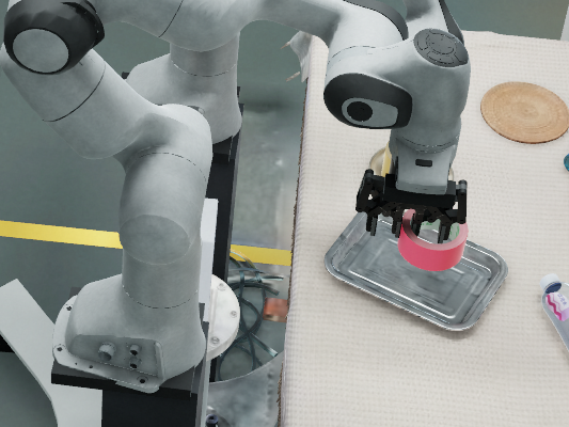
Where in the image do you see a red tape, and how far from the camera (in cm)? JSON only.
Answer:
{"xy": [413, 249], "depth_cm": 267.5}

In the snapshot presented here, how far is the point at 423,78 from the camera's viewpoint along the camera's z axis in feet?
7.14

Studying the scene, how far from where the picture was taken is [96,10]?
7.009 ft

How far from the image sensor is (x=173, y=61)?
287.1 centimetres

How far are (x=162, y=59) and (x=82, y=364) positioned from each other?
1.933 ft

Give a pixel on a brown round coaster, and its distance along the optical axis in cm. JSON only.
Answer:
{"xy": [520, 110], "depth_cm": 309.3}

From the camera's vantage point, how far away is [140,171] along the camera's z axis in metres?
2.35

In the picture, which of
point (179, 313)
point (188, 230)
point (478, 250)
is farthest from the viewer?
point (478, 250)

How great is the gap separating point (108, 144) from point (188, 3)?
0.847ft

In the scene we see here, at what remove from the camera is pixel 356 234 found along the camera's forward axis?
2842 mm

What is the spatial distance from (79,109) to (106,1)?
0.18 m

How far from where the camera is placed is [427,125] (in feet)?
7.30

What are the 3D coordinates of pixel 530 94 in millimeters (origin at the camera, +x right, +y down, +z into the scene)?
(429, -208, 3125)

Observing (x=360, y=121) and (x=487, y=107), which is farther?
(x=487, y=107)

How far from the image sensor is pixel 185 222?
2314 mm

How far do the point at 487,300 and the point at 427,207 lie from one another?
437mm

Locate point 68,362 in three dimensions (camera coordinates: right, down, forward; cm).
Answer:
(-31.2, 21.5, 259.0)

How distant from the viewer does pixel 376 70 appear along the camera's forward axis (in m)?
2.19

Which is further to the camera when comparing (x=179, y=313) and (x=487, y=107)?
(x=487, y=107)
